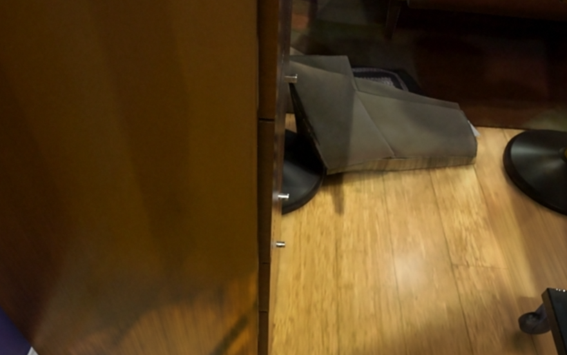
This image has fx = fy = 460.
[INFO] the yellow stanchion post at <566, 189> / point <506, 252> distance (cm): 29
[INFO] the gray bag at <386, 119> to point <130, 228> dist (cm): 94
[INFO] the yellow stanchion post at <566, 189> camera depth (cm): 122
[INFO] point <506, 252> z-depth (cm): 110
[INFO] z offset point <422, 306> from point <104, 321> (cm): 29
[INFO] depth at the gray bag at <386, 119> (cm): 131
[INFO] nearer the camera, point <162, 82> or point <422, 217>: point <162, 82>
